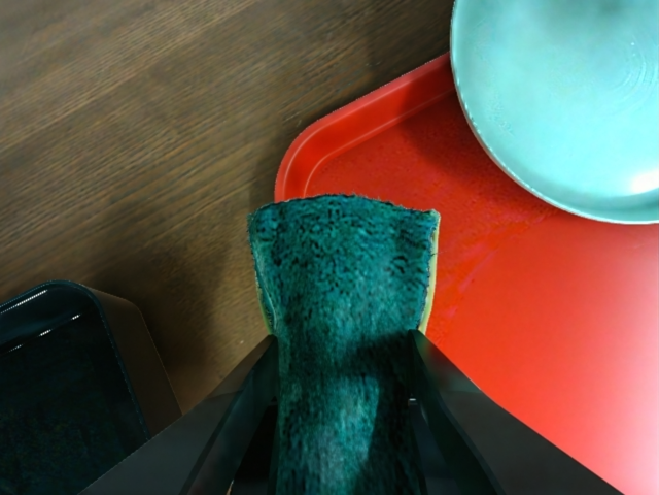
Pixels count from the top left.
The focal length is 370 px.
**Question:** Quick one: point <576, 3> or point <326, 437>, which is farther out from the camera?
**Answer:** Point <576, 3>

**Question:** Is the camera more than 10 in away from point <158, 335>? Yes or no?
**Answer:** No

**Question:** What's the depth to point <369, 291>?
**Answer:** 3.5 in

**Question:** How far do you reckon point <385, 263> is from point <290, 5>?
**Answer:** 8.7 in

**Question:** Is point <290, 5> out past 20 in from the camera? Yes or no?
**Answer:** No

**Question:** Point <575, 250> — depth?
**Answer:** 7.9 in

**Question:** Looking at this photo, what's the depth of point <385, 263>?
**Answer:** 3.5 in

